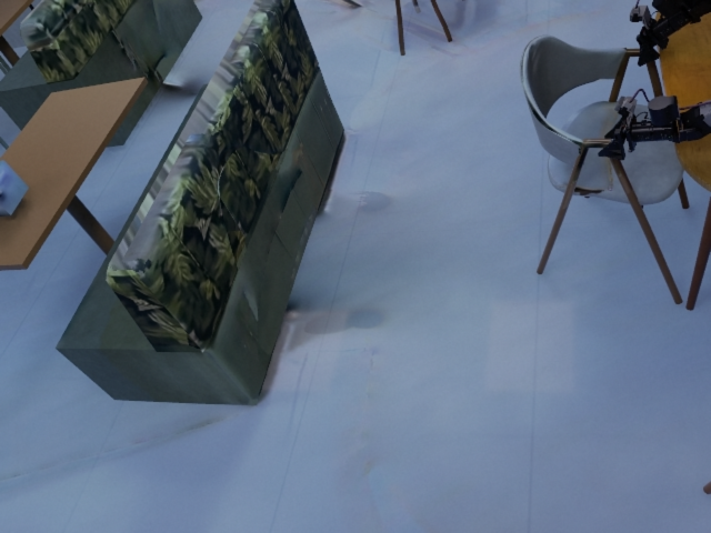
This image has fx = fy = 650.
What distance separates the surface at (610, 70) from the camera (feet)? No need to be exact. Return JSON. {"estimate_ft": 7}
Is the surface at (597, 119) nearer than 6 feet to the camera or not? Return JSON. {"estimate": false}
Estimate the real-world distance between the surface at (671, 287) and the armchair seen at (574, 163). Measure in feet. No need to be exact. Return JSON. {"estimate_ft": 2}
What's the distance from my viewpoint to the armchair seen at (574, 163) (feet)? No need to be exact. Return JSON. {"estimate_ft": 7}
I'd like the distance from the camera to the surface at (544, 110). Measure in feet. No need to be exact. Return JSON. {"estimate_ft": 7}
